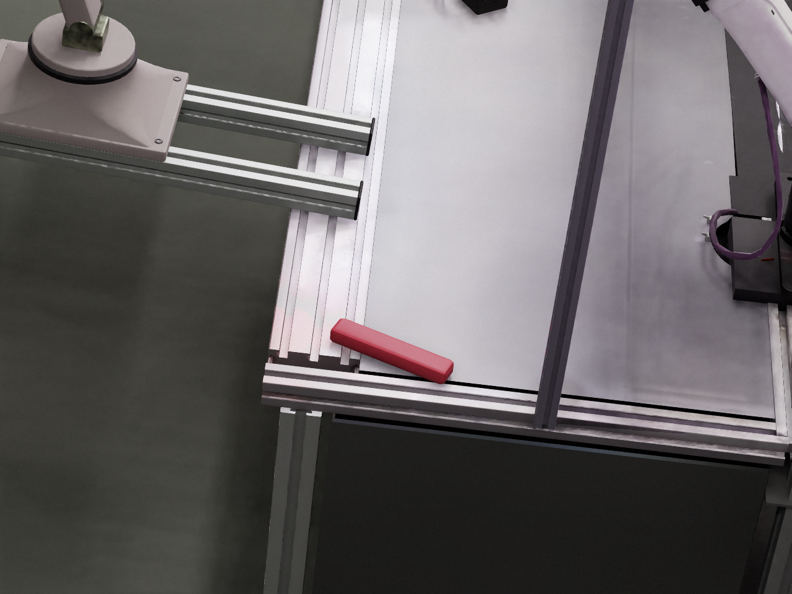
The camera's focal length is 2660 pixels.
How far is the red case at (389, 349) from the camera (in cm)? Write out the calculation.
Physical span ≈ 12.7 cm
Edge pixels: (332, 327), (451, 374)
Span in the image = √((451 - 332)² + (374 - 327)²) = 128 px
Distance from the camera = focal length × physical span / span in the image = 2660 × 12.7 / 128 = 263.9 cm
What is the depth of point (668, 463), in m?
2.57
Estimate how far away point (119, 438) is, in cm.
382.3
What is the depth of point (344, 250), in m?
2.71
